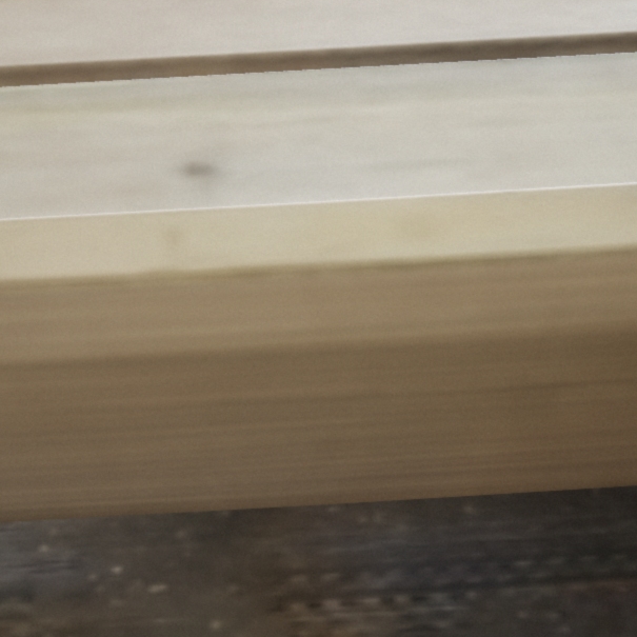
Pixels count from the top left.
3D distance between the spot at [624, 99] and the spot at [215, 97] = 10.5 centimeters
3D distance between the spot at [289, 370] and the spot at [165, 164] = 6.0 centimeters
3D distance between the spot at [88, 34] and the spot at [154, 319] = 10.4 centimeters
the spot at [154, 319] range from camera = 17.9 centimeters
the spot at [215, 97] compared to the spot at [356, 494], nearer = the spot at [215, 97]
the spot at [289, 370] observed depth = 20.0 centimeters
